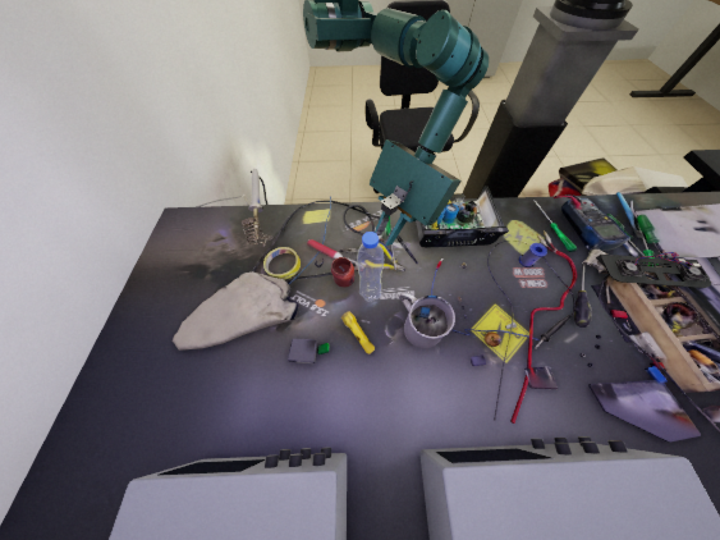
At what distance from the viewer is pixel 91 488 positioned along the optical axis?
0.422 metres

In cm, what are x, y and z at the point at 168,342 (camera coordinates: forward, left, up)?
(54.7, 42.2, -16.3)

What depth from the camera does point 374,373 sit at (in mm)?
493

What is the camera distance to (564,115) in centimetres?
59.3

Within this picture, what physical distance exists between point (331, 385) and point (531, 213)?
72.6 cm

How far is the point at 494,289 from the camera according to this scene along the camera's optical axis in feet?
1.890

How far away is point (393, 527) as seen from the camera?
37.3 centimetres

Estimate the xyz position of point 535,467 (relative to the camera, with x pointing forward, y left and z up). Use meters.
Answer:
(0.280, -0.216, -0.245)

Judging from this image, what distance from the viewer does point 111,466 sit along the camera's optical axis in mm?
436

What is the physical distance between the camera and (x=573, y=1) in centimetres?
45.9

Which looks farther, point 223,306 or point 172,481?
point 223,306

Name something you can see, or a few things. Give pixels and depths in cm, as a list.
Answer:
- black panel (631, 274): 51.8 cm
- grey cloth (255, 307): 55.5 cm
- white rectangular board (707, 237): 61.7 cm
- blue multimeter (604, 233): 59.7 cm

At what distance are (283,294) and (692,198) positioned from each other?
1238mm

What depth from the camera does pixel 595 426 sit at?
42.5 centimetres

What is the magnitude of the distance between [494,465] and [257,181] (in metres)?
0.751

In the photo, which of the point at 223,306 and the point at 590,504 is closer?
the point at 590,504

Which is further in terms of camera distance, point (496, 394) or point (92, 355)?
point (92, 355)

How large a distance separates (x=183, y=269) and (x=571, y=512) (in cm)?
84.4
